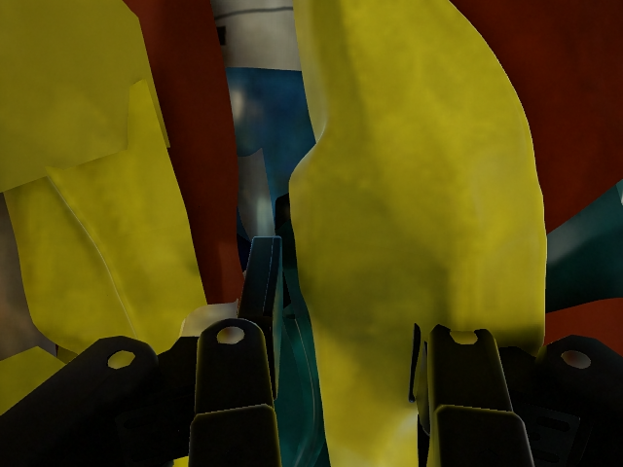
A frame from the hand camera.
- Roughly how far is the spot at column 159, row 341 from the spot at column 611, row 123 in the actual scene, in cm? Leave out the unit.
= 11.9
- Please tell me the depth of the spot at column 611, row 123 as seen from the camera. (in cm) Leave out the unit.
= 10.6
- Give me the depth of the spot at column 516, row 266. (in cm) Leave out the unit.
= 9.8
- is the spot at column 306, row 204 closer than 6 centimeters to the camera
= no
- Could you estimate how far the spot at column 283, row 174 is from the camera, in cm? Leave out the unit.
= 15.6
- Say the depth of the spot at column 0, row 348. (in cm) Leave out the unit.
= 15.0
